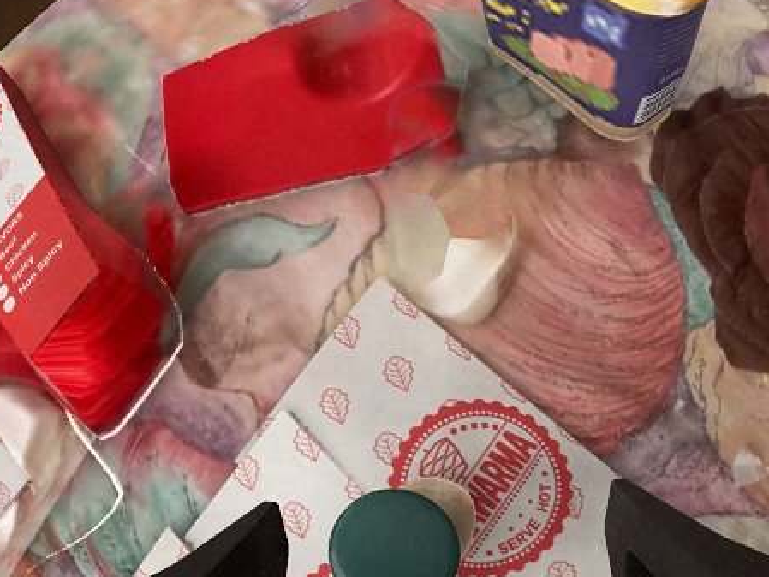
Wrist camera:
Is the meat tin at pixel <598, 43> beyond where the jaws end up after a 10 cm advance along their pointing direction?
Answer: Yep
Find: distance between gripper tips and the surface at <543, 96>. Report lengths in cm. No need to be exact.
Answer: About 26 cm
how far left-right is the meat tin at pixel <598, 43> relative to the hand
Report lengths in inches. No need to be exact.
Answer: 3 in right
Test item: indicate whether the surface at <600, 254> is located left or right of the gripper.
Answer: Right
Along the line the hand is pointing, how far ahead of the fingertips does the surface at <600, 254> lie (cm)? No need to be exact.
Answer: About 18 cm
